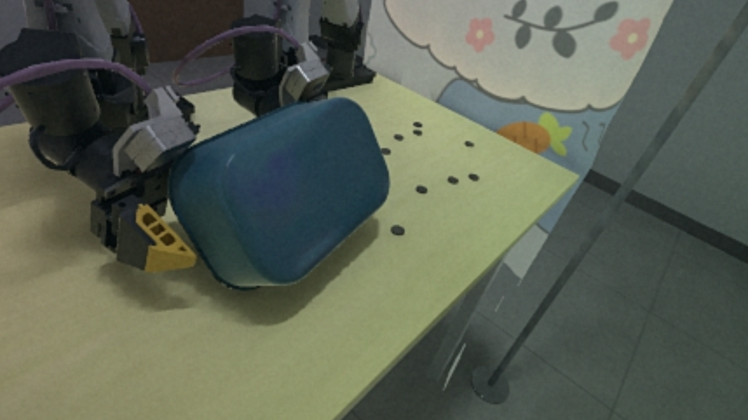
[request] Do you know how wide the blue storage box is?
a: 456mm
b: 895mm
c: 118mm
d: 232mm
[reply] d
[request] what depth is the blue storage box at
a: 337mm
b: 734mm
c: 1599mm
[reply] a
